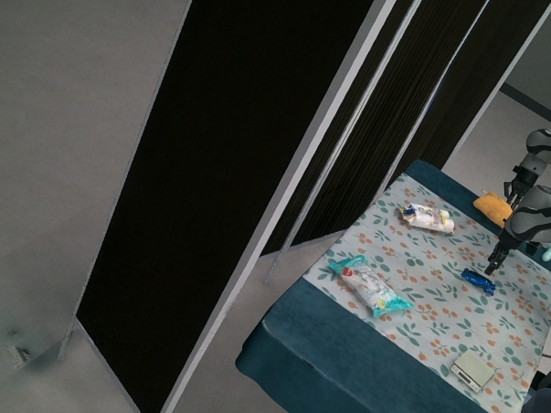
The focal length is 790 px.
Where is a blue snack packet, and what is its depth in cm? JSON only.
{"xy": [482, 280], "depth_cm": 259.8}
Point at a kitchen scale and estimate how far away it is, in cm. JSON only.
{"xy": [477, 377], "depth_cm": 221.1}
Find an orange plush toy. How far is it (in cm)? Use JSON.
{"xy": [497, 215], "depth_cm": 293.0}
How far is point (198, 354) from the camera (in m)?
2.084
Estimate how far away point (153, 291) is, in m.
2.194
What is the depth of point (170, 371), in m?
2.190
